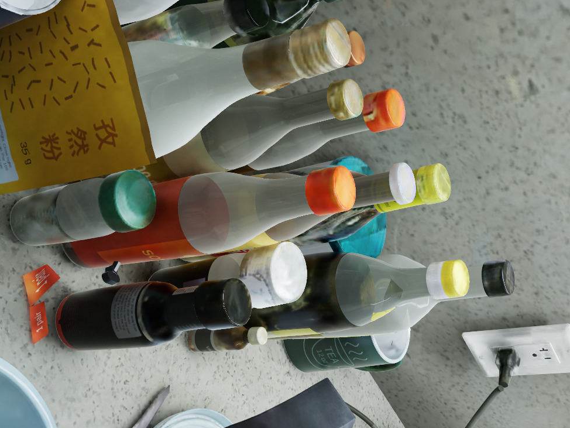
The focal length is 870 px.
Estimate the camera's range to the socket at 540,351. Give it in m. Roughly is fine. Leave out the unit.

0.90

Report the depth value at the small black sauce bottle at 125,327. Give it in m. Roughly is fine. Leave out the unit.

0.63

Range to the spot at pixel 445,266 (m)? Roughly is fine. Leave out the unit.

0.69

Quick one: depth of the spot at pixel 9,217 (m)? Roughly is fine. Leave out the unit.

0.65

